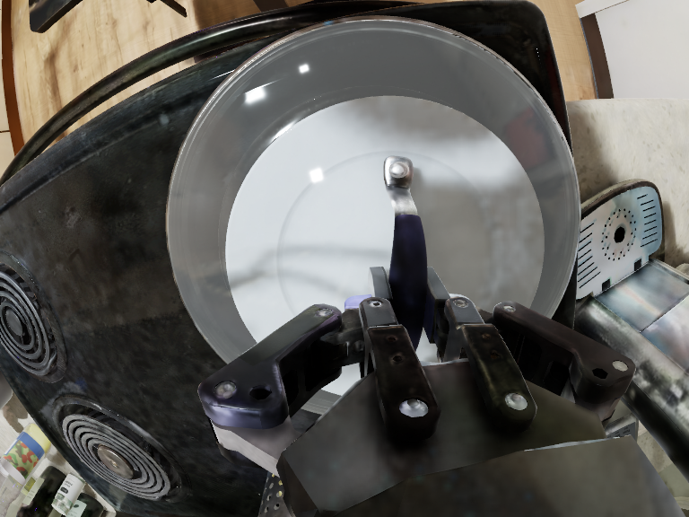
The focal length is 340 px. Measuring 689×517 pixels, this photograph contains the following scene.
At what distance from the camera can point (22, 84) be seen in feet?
3.016

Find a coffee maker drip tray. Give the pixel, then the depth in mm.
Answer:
(632, 228), 262 mm

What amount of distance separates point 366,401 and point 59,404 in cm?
49.3

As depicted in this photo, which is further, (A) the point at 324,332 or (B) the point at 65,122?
(B) the point at 65,122

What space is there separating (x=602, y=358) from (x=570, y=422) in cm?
3.2

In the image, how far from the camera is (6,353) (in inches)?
11.77

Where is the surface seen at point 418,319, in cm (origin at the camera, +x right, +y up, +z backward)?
(3.3, -2.7, -14.6)

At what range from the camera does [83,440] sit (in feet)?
1.086

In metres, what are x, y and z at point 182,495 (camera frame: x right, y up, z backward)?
(-0.239, -0.349, -0.371)

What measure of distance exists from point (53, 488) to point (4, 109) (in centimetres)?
151.9

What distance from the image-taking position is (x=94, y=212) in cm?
23.4

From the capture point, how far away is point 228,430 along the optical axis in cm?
7.4

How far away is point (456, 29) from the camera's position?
0.608 ft

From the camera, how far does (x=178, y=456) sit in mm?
339

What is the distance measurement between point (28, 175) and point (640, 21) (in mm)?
1504

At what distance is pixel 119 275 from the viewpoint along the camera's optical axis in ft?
0.833

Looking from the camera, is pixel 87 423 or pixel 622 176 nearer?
pixel 622 176
